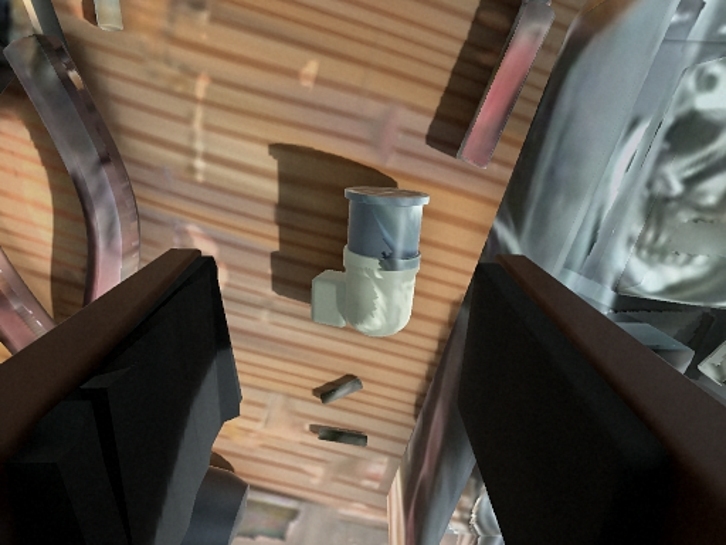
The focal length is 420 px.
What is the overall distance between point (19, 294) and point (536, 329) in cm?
15.0

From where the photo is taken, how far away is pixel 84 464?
2.9cm

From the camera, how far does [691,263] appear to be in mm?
114

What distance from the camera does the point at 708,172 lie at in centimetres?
10.9

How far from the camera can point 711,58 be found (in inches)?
4.72

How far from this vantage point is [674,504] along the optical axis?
27 mm

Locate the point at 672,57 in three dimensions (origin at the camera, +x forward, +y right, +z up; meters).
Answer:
(0.120, 0.089, 0.061)

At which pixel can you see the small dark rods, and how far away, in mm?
[325,433], 151 mm

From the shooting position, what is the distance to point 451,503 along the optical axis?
10.3 centimetres

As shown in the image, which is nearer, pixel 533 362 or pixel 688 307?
pixel 533 362

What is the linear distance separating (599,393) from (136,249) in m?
0.129

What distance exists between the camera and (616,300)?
139 mm

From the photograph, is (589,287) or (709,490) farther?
(589,287)

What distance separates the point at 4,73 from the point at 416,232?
118mm

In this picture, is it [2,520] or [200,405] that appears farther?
[200,405]

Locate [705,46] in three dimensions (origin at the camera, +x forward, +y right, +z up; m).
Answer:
(0.119, 0.097, 0.064)

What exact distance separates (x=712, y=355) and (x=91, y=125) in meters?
0.205

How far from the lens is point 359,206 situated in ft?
0.373
